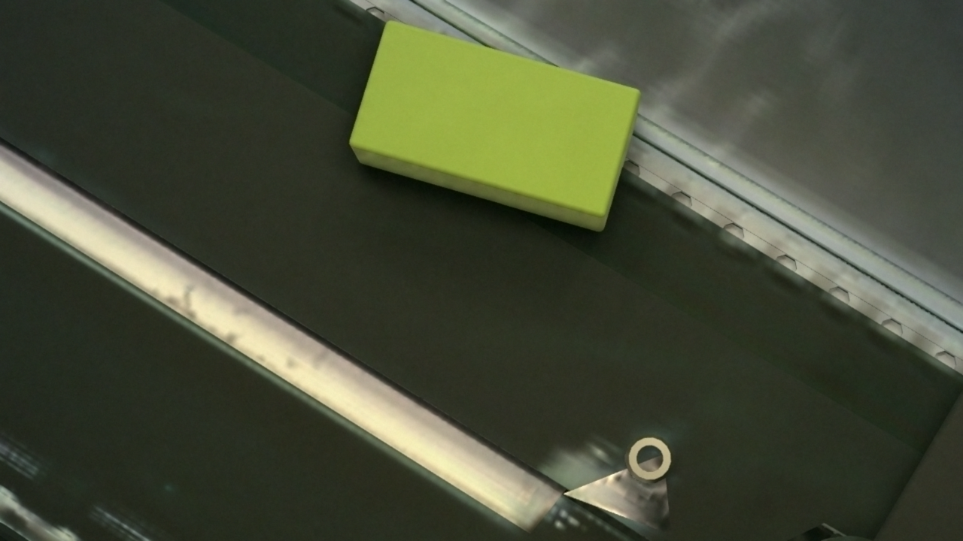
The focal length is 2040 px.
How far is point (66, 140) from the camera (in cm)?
39.5
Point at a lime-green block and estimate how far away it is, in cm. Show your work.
Position in the image: (550, 132)
Opposite edges: (365, 88), (624, 162)
Apparent size = √((624 − 365)² + (162 − 88)²) = 269 px
Physical size ≈ 4.9 cm
Depth = focal length × physical size / apparent size = 2040 × 4.9 / 269 = 37.2 cm
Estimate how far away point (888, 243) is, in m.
0.392
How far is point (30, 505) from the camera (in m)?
0.391
